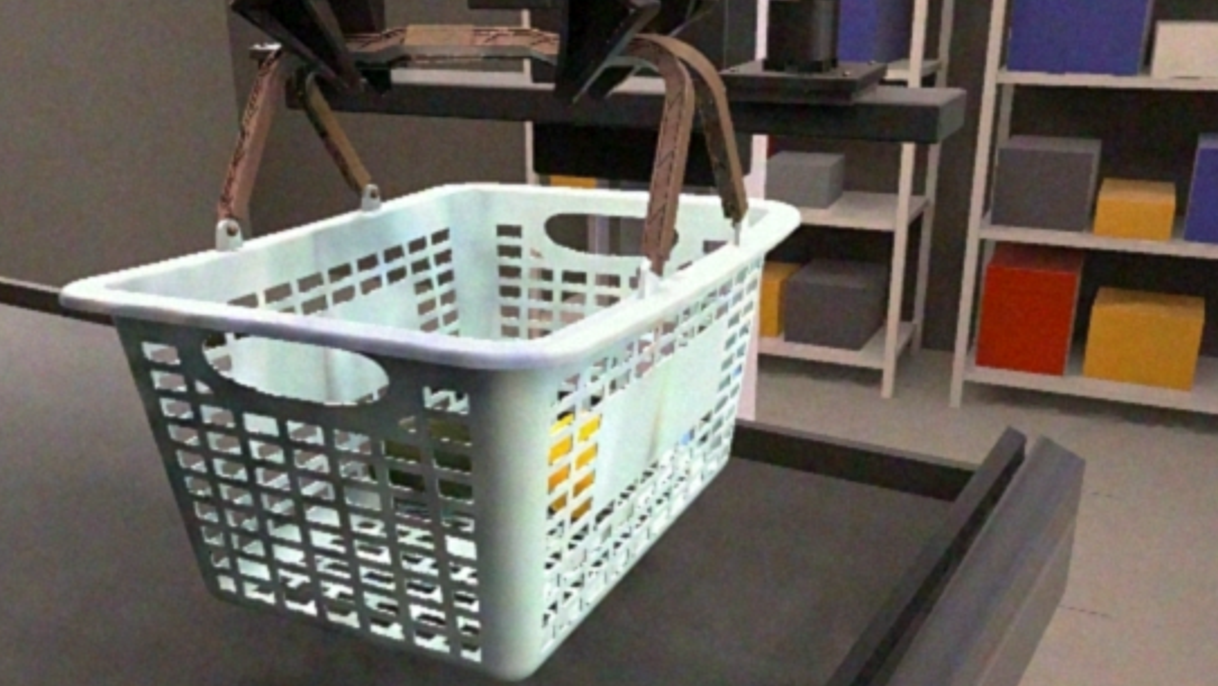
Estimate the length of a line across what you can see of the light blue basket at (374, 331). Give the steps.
True span ~ 35.8 cm
Edge pixels: (240, 132), (676, 518)
Apparent span = sqrt((676 - 240)**2 + (518 - 132)**2) = 582 px
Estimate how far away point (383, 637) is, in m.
0.602
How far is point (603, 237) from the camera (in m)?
1.338
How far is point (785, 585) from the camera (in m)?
0.772
